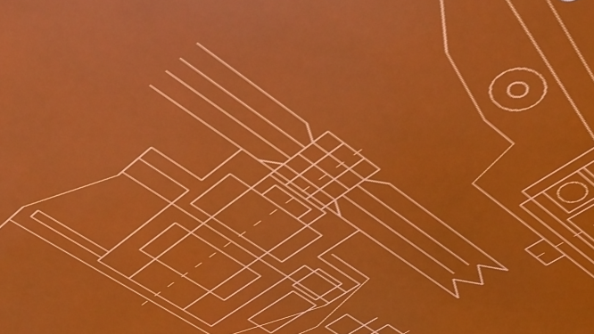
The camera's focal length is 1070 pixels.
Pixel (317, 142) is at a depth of 293 millimeters.
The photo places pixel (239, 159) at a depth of 299 millimeters.
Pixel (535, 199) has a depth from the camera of 302 millimeters.
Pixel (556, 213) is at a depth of 305 millimeters.
